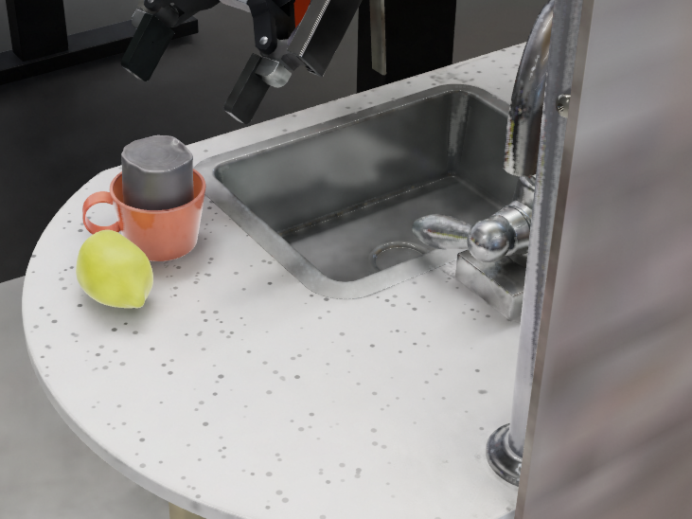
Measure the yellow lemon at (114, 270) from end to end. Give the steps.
Actual span ≈ 4.7 cm
Edges: (78, 252), (151, 288)
Apparent span = √((151 - 78)² + (288 - 252)²) = 81 px
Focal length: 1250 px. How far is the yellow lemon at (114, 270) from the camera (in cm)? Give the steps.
Depth = focal length · actual span / apparent span = 1250 · 4.7 / 81 = 72.5 cm
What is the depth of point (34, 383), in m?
1.506
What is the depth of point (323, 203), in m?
0.916
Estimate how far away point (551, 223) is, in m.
0.539
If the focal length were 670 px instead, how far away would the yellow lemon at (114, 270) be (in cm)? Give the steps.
Depth = focal length · actual span / apparent span = 670 · 4.7 / 81 = 38.9 cm
